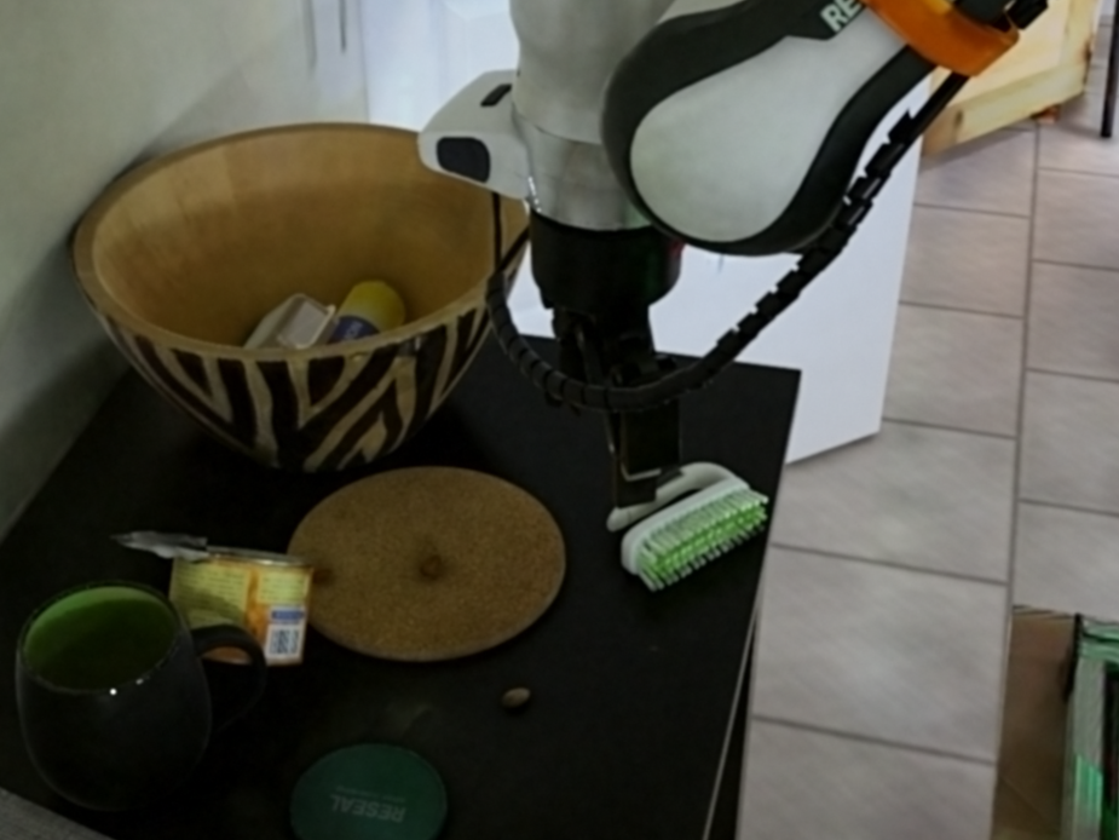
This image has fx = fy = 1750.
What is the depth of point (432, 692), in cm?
105.5
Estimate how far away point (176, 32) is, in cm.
133.8
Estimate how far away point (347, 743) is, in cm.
102.6
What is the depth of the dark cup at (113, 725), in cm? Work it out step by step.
Real size ≈ 12.1 cm
Endpoints: (79, 804), (169, 599)
Size in pixels = √((169 − 79)² + (804 − 599)²) = 224 px
Depth = focal length × real size ÷ size in pixels = 1750 × 12.1 ÷ 224 = 94.5 cm
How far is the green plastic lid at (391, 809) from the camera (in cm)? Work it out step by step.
Real size ≈ 8.7 cm
Endpoints: (290, 809), (446, 809)
Size in pixels = 446 − 290 = 156 px
Depth = focal length × real size ÷ size in pixels = 1750 × 8.7 ÷ 156 = 97.6 cm
